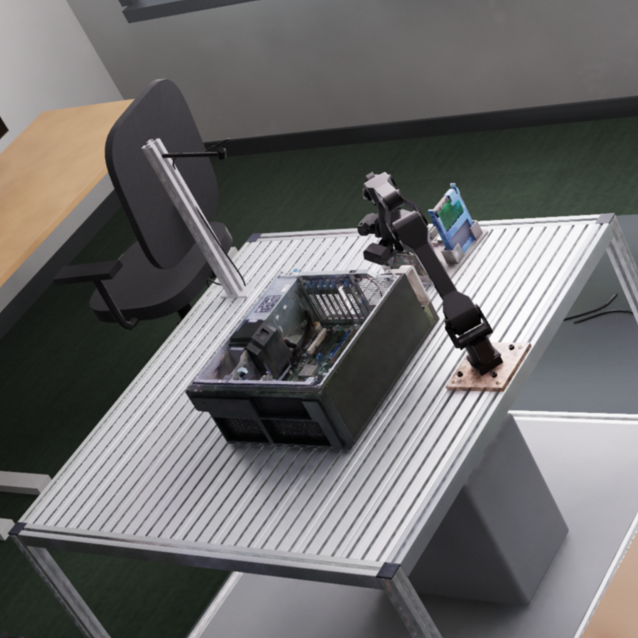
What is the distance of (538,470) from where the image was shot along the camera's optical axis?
4.09 metres

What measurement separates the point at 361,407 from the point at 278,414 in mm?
191

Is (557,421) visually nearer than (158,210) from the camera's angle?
Yes

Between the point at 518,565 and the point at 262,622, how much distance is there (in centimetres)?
81.4

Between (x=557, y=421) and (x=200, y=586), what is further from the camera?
(x=200, y=586)

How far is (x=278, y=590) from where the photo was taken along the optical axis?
453.4 cm

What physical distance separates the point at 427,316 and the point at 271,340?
1.261 ft

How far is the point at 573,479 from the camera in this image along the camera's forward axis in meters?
4.36

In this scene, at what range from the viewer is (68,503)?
404.9 centimetres

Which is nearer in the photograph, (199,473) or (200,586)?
(199,473)

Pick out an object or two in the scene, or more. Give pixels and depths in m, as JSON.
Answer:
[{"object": "hard drive", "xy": [450, 222], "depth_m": 4.101}]

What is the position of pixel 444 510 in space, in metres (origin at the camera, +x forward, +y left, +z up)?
(3.436, -0.264, -0.403)

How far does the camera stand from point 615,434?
4.43 m

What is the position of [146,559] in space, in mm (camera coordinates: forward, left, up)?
(3780, 401, -558)

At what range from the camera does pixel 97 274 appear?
17.515 ft

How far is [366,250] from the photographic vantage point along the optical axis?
405.8 cm

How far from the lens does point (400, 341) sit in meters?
3.84

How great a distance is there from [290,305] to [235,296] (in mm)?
467
